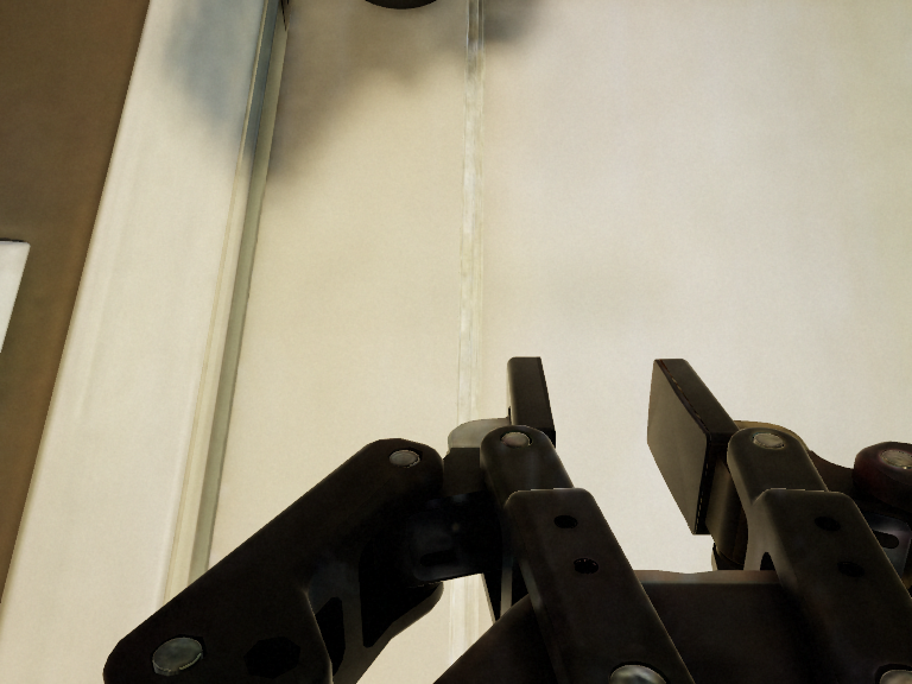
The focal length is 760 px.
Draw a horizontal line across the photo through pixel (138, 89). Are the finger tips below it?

yes

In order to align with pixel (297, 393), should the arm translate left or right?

left

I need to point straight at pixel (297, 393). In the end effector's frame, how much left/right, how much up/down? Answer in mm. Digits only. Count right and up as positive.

-102, -69

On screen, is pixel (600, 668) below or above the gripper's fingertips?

below

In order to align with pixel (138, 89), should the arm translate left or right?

left

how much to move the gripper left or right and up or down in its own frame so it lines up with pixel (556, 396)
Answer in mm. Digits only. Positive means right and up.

15, -80

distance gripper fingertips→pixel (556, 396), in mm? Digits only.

190

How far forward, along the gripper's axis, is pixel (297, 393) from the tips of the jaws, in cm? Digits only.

15.0

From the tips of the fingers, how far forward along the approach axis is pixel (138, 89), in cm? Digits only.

23.7

